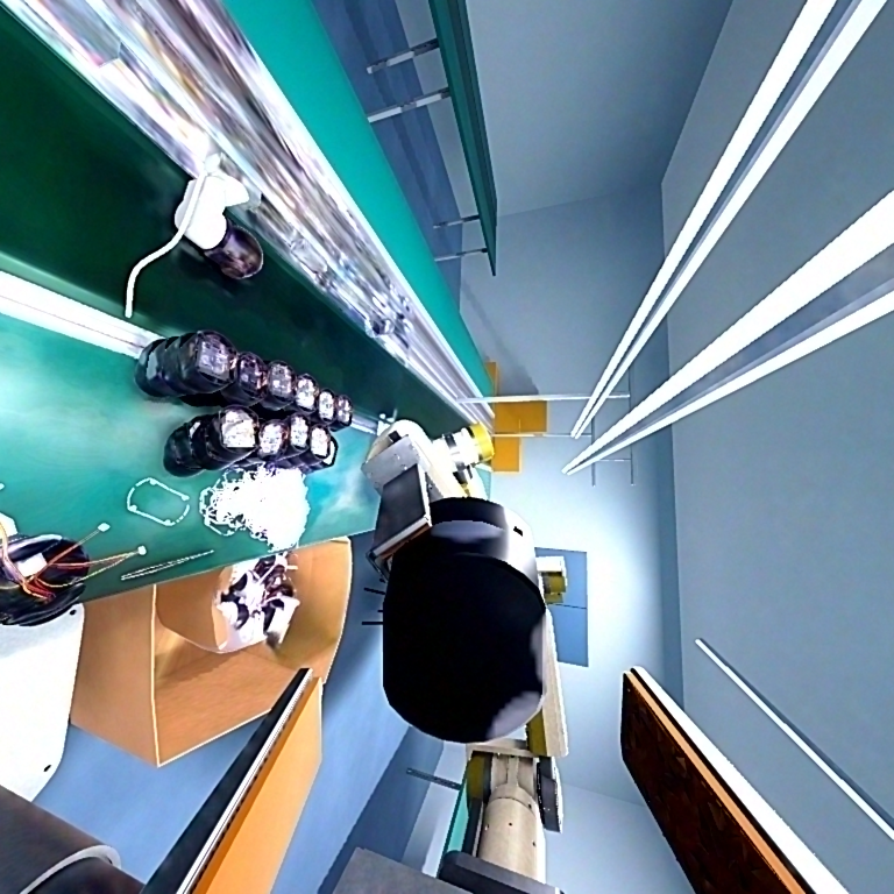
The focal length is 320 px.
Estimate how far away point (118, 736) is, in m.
0.958
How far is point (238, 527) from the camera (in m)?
0.659
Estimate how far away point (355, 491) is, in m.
1.073
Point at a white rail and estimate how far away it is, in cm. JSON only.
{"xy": [27, 297], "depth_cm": 38.6}
